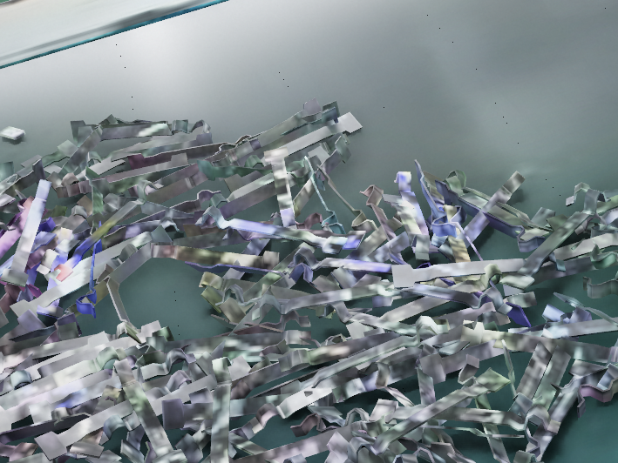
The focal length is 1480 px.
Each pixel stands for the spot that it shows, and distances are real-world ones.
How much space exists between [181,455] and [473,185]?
10.1 cm

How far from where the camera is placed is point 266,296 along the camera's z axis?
280mm

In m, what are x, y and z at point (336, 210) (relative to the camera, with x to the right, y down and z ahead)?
(0.006, -0.005, 0.324)

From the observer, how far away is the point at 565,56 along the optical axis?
1.182 feet

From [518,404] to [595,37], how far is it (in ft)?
0.48

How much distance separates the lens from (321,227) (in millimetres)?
320

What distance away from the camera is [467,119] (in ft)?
1.13

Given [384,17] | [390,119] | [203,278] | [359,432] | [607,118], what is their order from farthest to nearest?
[384,17] > [390,119] > [607,118] > [203,278] > [359,432]

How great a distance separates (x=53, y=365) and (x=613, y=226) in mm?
112

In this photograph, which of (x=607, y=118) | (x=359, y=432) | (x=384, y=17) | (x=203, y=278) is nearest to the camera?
(x=359, y=432)

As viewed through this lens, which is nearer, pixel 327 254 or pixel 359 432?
pixel 359 432

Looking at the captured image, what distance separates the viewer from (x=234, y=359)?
0.28 metres

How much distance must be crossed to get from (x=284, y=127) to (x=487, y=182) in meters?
0.06

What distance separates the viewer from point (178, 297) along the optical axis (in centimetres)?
31.0

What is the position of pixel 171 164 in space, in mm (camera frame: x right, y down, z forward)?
(-33, -16, 352)

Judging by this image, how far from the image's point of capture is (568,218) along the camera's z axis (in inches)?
11.52

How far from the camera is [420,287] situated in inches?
10.84

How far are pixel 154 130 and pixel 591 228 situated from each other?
0.414ft

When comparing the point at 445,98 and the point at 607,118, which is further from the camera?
the point at 445,98

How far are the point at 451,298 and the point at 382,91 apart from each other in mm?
108

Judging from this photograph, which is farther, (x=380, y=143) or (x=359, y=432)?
(x=380, y=143)

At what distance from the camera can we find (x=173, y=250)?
12.50 inches

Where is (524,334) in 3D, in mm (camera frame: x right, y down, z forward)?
(38, 18, 262)
